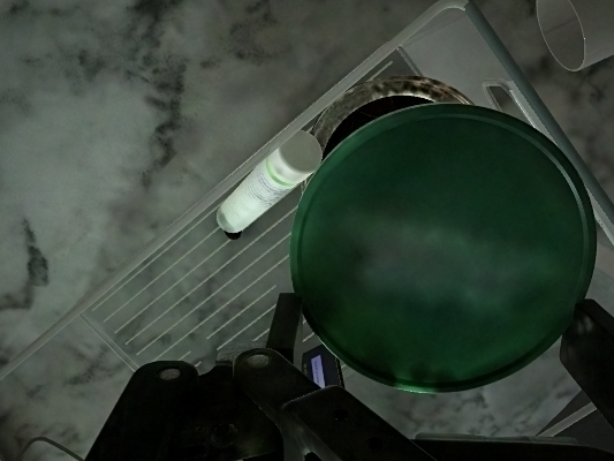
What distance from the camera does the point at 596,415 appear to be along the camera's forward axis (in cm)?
67.5

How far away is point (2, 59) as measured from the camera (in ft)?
0.931

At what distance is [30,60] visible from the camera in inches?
11.16

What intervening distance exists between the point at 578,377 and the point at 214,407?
0.103 meters

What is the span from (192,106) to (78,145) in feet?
0.228

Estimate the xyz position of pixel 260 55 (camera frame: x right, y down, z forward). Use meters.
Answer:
(-0.025, -0.094, 0.280)

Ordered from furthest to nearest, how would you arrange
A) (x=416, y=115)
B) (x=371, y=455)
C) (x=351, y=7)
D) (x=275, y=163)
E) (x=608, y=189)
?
(x=608, y=189), (x=351, y=7), (x=275, y=163), (x=416, y=115), (x=371, y=455)

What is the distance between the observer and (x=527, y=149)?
139 mm

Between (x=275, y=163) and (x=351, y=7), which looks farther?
(x=351, y=7)

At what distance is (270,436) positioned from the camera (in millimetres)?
116

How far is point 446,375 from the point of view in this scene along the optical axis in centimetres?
16.0

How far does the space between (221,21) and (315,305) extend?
18.6cm

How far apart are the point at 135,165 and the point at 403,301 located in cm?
20.1

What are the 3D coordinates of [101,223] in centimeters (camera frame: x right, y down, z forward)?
(-12.1, -0.4, 30.8)

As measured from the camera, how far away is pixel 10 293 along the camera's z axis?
32.1cm

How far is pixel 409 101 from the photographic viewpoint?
10.36 inches

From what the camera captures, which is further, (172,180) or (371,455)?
(172,180)
